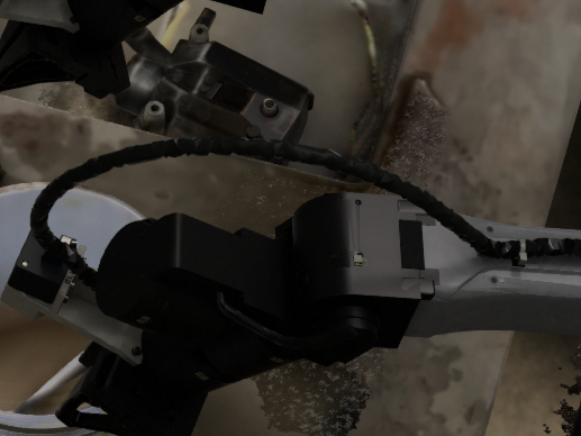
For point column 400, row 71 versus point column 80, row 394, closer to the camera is point column 80, row 394.
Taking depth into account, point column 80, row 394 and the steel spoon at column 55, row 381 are 0.29 meters apart.
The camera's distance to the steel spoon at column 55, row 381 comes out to 2.06 meters.
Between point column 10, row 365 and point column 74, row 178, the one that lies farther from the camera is point column 10, row 365.
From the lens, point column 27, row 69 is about 2.10 meters away.
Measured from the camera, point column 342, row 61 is 2.49 meters away.
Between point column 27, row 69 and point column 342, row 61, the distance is 0.46 meters.
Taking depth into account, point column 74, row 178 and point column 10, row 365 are 0.52 meters apart.
